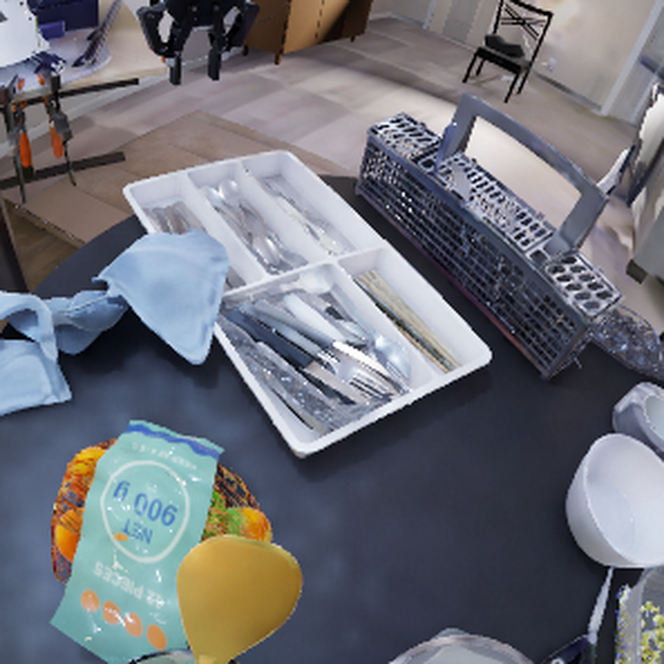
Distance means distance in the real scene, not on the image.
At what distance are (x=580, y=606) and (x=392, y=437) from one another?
11.60 inches

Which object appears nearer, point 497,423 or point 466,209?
point 497,423

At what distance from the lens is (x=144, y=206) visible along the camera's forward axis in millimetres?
725

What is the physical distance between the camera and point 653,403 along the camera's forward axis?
638 mm

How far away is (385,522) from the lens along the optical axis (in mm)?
476

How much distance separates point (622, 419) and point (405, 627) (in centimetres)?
43.0

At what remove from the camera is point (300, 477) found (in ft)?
1.610

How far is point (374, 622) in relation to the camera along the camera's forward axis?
15.95 inches

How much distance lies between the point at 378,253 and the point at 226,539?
54.7 cm

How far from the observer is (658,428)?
0.644 meters

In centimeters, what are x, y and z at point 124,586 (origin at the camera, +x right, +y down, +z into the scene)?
(-16.3, 19.3, 32.8)

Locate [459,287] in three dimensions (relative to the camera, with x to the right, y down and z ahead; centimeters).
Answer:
(18.7, -7.0, 72.6)

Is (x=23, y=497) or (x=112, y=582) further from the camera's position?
(x=23, y=497)

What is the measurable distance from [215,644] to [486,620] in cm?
32.1

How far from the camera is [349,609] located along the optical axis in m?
0.410

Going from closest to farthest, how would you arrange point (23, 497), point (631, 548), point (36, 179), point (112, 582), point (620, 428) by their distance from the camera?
point (112, 582) → point (23, 497) → point (631, 548) → point (620, 428) → point (36, 179)

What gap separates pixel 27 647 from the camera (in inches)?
12.57

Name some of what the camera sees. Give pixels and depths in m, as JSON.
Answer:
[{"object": "white cutlery tray", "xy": [224, 231], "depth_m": 0.664}, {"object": "dishwasher cutlery basket", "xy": [553, 249], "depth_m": 0.634}]
